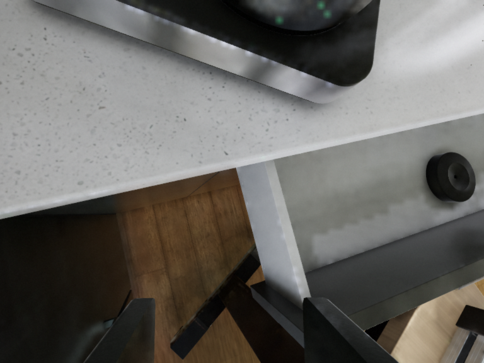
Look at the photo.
Which way should I jog the tool to line it up with point (297, 266), left or right?
[a] left
[b] right
=> b
relative position of point (53, 29) wrt fingertips in gripper coords
[a] left: 12 centimeters; up: 16 centimeters; forward: 9 centimeters
[b] right: 12 centimeters; up: 16 centimeters; forward: 9 centimeters
[c] left: 12 centimeters; down: 16 centimeters; forward: 9 centimeters
[d] right: 12 centimeters; down: 16 centimeters; forward: 9 centimeters
=> a
What is the forward (approach-axis) distance from the jaw tips to point (297, 266)?
[a] 37 centimeters
[b] 19 centimeters
=> b
